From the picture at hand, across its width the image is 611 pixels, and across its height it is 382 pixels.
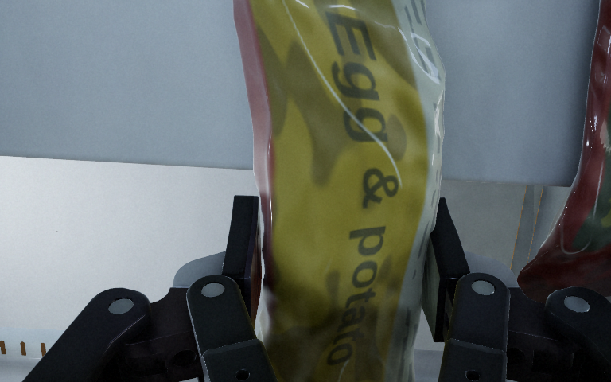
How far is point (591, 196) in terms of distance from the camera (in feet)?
0.681

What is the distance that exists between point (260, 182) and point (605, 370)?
0.300 feet

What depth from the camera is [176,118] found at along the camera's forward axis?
0.228 meters

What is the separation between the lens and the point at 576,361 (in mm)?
149

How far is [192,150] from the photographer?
0.233m

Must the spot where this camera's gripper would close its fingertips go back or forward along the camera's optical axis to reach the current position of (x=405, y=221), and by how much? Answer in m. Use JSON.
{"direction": "back", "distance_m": 0.029}

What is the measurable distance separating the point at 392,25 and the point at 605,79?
0.284 ft

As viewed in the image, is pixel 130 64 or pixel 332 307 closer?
pixel 332 307

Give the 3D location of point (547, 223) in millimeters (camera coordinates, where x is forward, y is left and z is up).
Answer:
(439, -162, -22)

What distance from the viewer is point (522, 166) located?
0.763 ft

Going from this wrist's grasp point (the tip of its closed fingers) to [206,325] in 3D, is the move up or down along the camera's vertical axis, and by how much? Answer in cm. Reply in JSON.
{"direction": "down", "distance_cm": 2.0}

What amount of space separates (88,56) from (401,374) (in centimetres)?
14.4

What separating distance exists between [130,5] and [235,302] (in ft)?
0.389

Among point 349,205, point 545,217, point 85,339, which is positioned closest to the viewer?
point 85,339

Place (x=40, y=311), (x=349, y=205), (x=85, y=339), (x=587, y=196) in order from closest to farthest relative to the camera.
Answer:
(x=85, y=339) < (x=349, y=205) < (x=587, y=196) < (x=40, y=311)

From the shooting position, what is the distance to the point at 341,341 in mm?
176

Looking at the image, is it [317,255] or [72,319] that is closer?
[317,255]

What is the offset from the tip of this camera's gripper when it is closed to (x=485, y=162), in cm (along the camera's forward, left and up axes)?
(4.0, -5.5, 1.8)

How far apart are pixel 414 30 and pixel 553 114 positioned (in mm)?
100

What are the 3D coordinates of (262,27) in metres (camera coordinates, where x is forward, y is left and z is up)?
(0.148, 0.010, 0.037)

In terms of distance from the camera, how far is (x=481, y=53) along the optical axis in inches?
8.57

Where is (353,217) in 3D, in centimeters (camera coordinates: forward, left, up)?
(16.3, -1.2, -0.7)

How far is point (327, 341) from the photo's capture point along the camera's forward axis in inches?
6.86

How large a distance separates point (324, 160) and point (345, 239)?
0.023m

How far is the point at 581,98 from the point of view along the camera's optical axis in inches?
8.77

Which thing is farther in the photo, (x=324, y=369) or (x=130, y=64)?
(x=130, y=64)

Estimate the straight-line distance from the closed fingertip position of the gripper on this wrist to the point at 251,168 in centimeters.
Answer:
5.4
